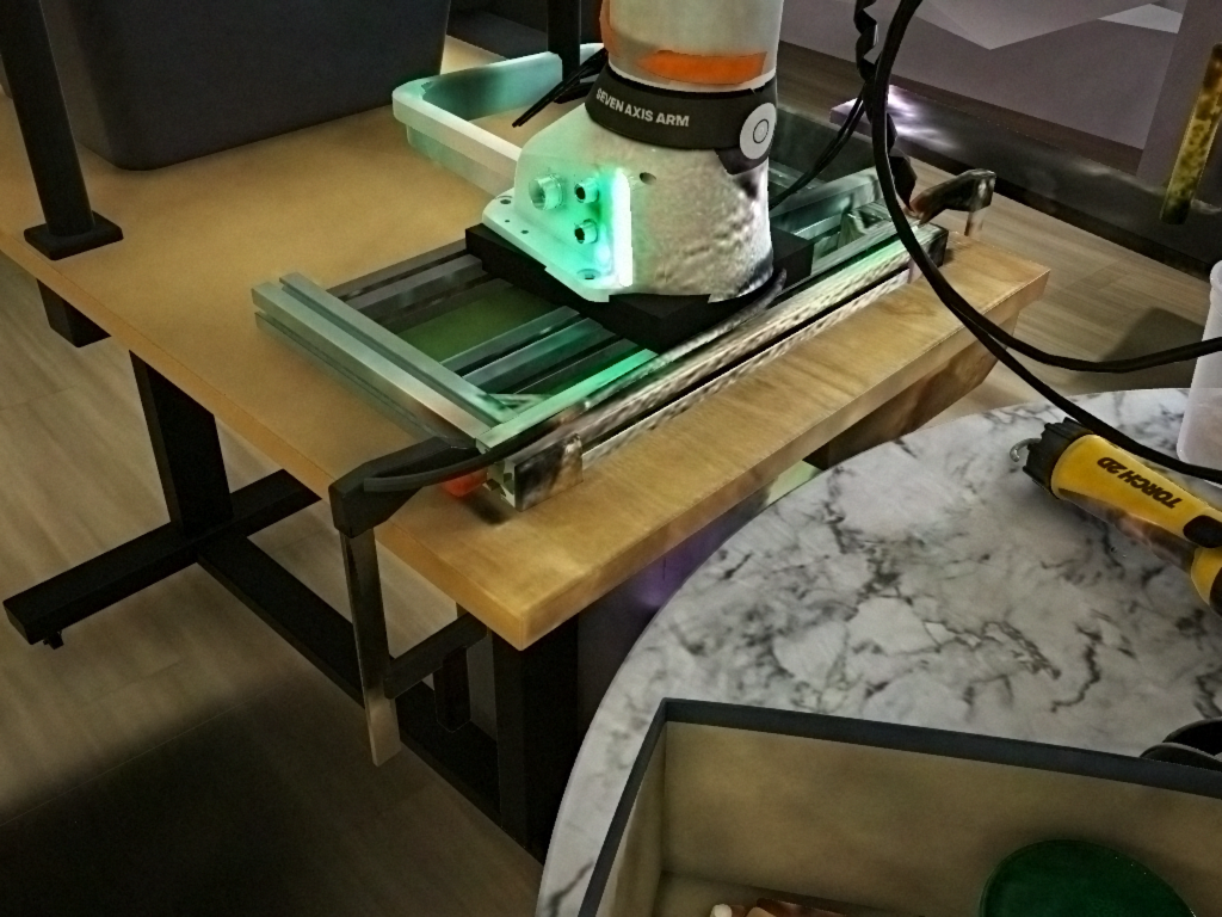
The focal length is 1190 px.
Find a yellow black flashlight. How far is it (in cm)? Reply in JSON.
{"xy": [1192, 540], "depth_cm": 70.7}
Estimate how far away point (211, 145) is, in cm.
108.5
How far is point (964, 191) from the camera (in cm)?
102.9
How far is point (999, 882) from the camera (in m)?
0.48
